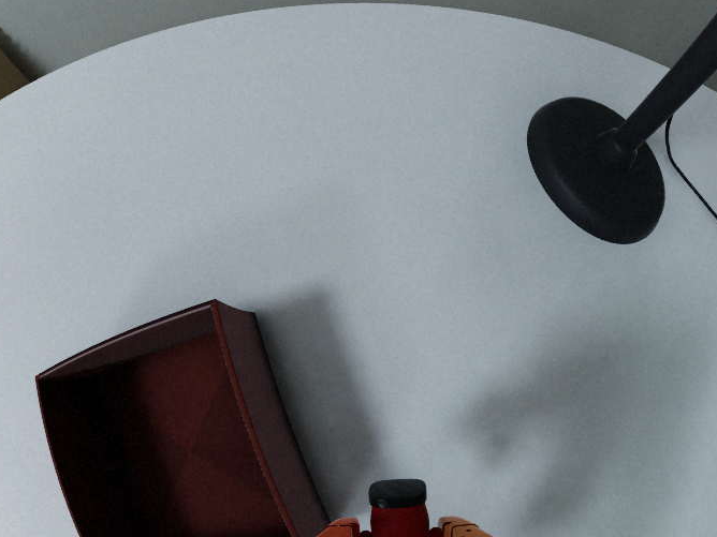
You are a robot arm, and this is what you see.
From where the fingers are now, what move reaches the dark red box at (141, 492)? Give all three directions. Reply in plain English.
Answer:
14.3 centimeters to the left, 3.6 centimeters down and 5.4 centimeters forward in the hand's frame.
